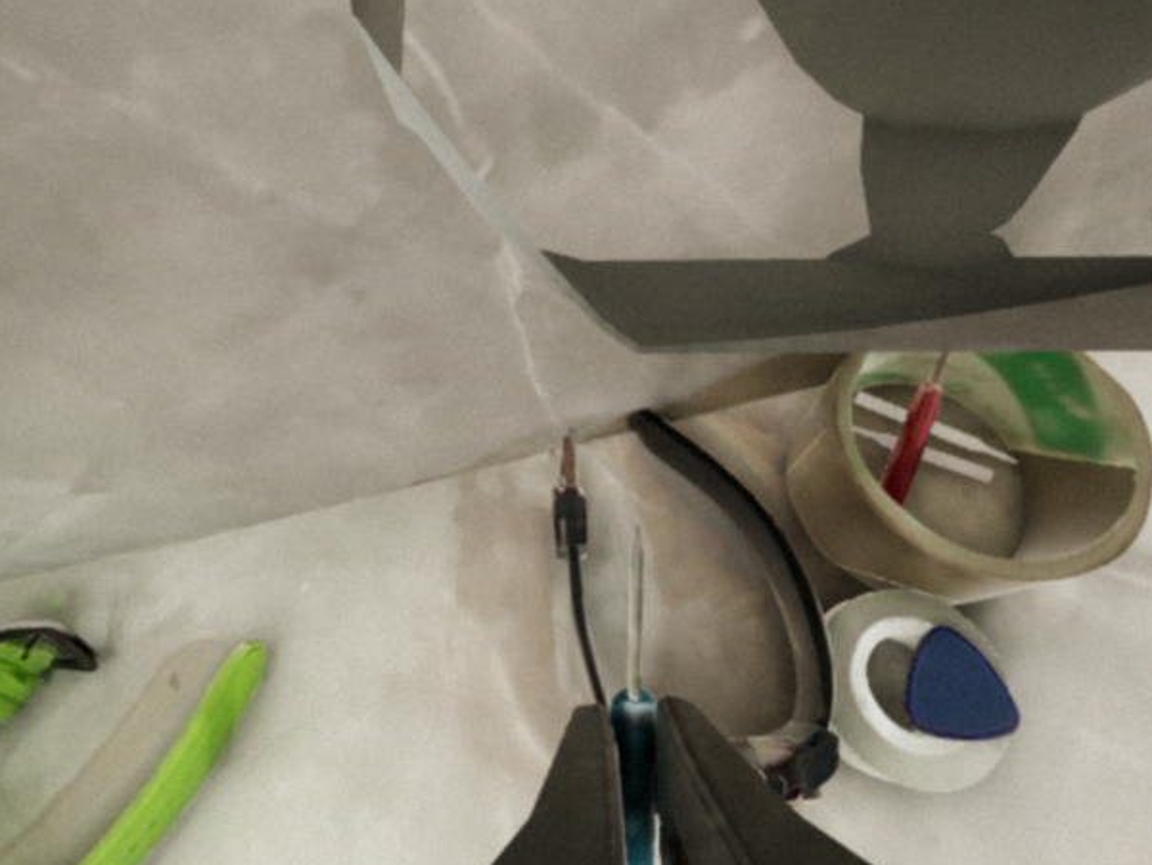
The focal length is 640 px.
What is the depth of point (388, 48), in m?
0.018
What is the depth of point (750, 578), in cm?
21.3
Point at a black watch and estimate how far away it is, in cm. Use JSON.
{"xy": [817, 750], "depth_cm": 15.7}
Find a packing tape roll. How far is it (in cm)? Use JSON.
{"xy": [1087, 409], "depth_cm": 19.1}
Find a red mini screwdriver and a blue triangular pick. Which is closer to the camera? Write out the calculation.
Red mini screwdriver: pixel (913, 453), depth ≈ 20.0 cm
Blue triangular pick: pixel (936, 697), depth ≈ 17.8 cm
Depths: 17.8 < 20.0
Closer: blue triangular pick
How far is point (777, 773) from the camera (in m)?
0.149
